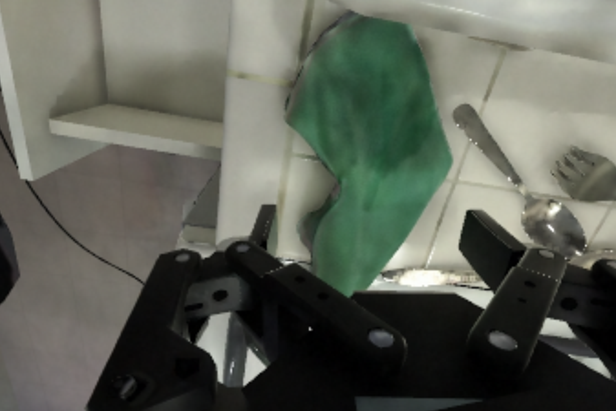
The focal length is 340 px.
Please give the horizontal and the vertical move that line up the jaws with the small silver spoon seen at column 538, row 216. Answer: Right by 5.2 inches, down by 1.2 inches
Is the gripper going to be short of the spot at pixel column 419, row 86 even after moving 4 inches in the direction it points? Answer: No
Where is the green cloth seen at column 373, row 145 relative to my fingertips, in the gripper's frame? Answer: Right by 0.3 inches, up by 1.1 inches, forward by 1.2 inches
